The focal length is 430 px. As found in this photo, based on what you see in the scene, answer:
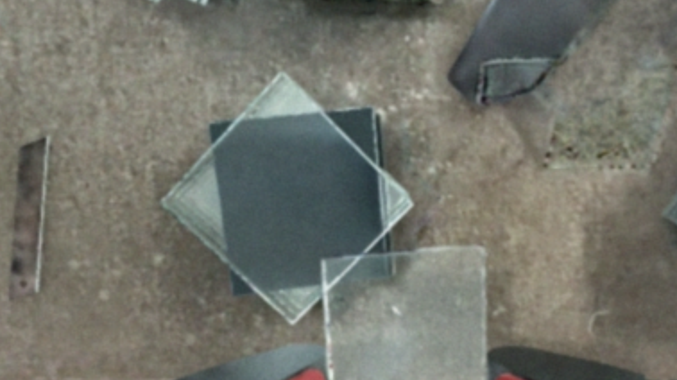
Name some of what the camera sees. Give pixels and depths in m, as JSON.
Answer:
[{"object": "small clear tile", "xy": [421, 355], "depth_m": 0.164}]

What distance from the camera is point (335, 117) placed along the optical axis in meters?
0.22

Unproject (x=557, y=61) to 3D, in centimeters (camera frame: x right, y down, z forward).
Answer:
(13.1, -7.6, 22.8)

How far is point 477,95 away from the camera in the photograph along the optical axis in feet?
0.76

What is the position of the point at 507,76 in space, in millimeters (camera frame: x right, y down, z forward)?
(99, -65, 227)

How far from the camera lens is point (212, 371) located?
0.17m

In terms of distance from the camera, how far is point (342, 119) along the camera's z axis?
223 mm

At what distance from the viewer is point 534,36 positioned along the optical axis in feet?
0.71

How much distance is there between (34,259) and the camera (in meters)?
0.32

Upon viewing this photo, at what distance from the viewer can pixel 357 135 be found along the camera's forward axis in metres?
0.22

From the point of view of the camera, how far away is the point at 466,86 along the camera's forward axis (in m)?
0.23
